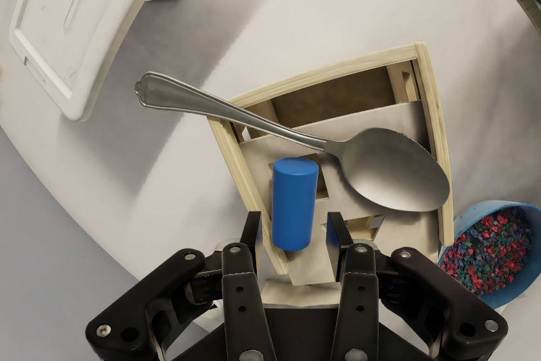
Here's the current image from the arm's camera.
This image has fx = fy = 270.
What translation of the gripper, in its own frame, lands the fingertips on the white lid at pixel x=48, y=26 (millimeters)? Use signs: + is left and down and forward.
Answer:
(249, -174, 78)
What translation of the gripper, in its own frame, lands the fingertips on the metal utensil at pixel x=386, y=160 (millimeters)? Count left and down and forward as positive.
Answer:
(-61, -33, 26)
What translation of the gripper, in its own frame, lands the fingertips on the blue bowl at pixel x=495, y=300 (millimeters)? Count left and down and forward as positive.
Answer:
(-292, 172, 77)
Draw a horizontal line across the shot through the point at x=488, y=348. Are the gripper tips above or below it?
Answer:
above
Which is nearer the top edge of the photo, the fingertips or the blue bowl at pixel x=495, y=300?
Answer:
the fingertips
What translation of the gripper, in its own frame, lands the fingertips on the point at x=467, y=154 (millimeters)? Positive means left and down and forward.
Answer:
(-207, -19, 131)
